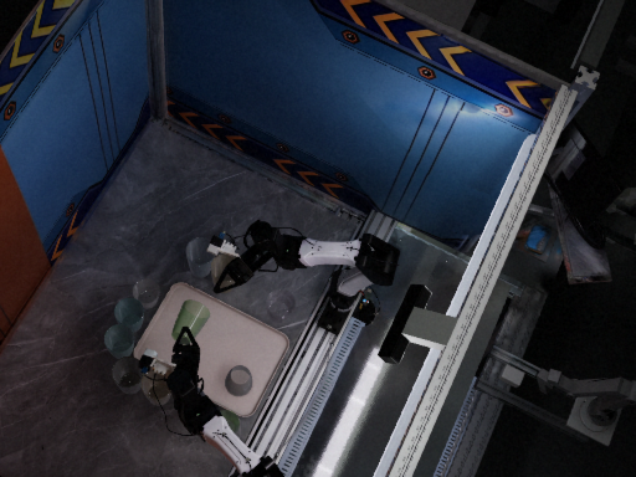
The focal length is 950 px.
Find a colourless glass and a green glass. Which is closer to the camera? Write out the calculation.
Colourless glass: at (282, 298), depth ~ 273.5 cm
Green glass: at (193, 313), depth ~ 244.1 cm
Comparison: 244.1 < 273.5
Answer: green glass
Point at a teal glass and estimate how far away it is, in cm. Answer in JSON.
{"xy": [113, 340], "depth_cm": 264.5}
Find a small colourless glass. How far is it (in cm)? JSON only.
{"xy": [147, 286], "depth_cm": 270.2}
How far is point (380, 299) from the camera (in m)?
2.814
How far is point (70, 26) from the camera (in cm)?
212.2
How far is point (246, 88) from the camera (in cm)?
264.0
